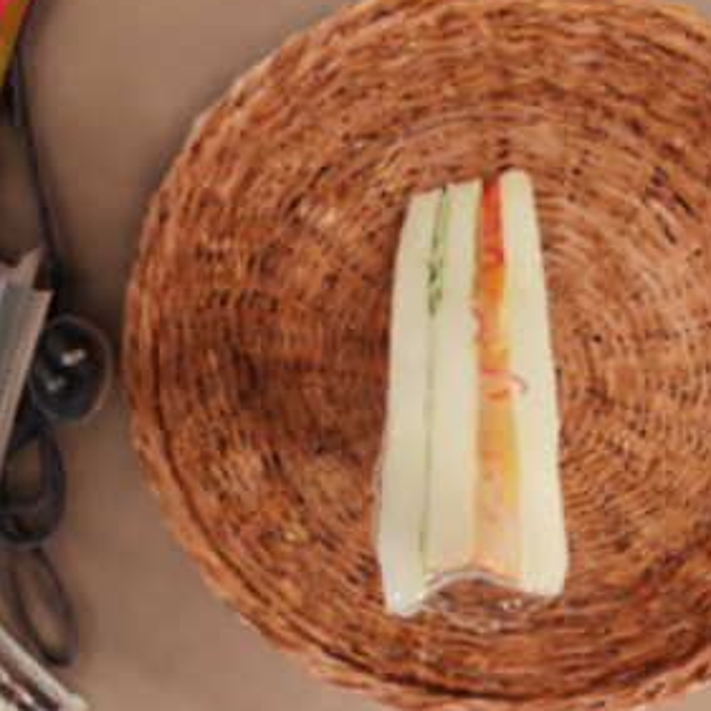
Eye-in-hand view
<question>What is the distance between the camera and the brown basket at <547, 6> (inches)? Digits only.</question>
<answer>8.0</answer>
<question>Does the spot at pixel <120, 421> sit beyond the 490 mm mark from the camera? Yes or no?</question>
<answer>no</answer>
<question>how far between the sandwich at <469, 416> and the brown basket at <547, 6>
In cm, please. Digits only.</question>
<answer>13.1</answer>
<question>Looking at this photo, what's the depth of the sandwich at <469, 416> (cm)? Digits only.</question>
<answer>20.6</answer>
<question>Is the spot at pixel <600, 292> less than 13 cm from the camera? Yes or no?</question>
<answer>no</answer>
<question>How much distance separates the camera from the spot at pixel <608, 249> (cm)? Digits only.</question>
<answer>24.8</answer>
